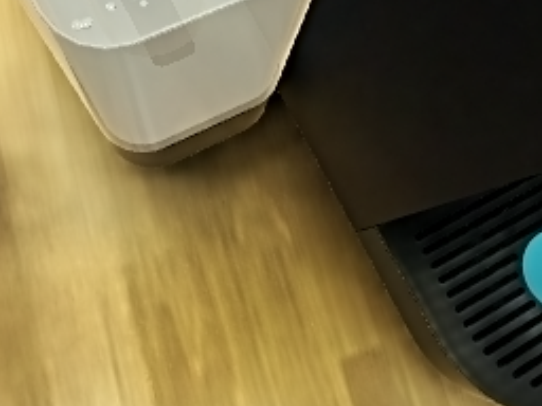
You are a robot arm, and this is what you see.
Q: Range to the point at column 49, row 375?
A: 19.5 cm
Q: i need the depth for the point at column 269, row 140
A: 22.6 cm
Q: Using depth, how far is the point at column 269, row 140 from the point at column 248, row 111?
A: 3.3 cm
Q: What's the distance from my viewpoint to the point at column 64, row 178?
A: 20.8 cm
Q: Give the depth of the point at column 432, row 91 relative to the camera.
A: 12.2 cm
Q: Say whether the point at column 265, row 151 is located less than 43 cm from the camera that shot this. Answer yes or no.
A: yes
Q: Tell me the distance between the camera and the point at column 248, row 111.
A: 19.4 cm
